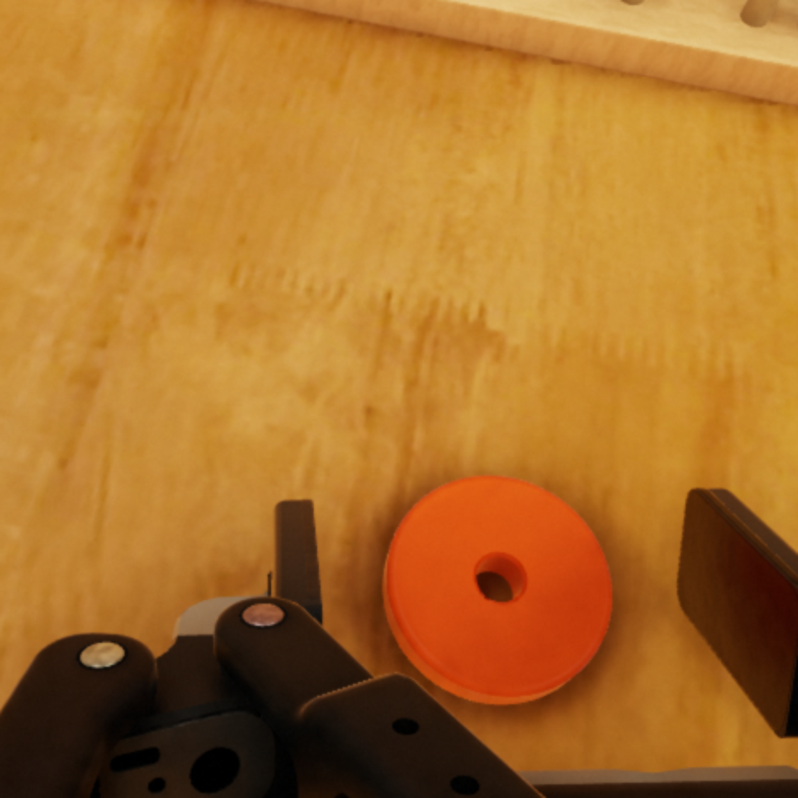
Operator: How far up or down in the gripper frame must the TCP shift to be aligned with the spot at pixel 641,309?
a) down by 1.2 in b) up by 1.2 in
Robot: b) up by 1.2 in
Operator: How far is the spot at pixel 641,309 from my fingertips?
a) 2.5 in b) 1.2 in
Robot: a) 2.5 in
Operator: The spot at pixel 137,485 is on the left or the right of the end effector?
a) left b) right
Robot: a) left
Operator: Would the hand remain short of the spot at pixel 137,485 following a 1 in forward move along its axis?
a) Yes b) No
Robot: b) No
